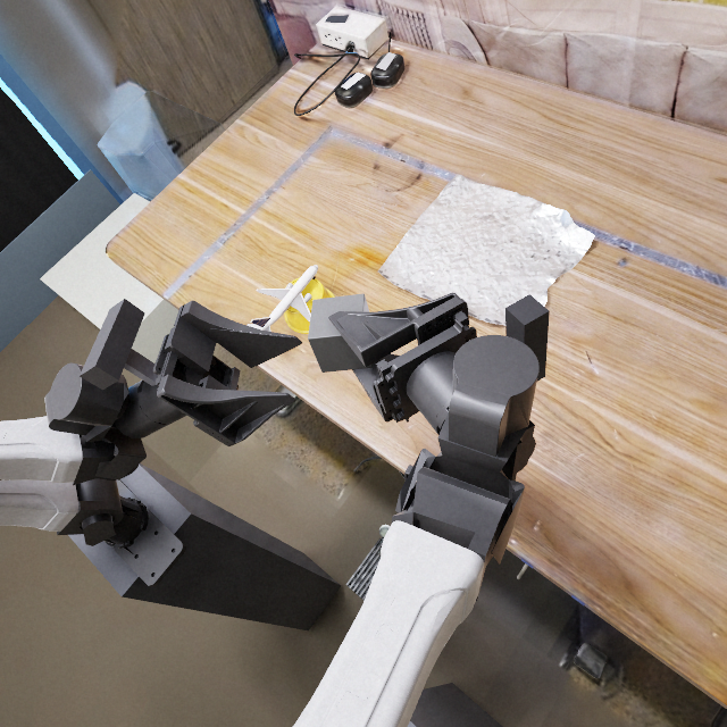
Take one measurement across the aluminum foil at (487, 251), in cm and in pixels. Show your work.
Real span ≈ 25.1 cm
Endpoints: (415, 223), (557, 278)
Span in pixels = √((557 - 415)² + (278 - 223)²) = 152 px
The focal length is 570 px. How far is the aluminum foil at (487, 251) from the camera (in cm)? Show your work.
Distance = focal length · real span / span in pixels = 570 · 25.1 / 152 = 94.1 cm
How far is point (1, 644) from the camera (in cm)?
168.2
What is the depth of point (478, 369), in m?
0.39
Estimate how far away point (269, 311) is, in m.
0.96
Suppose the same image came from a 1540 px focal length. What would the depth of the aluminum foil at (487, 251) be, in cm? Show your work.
Distance = focal length · real span / span in pixels = 1540 · 25.1 / 152 = 254.3 cm
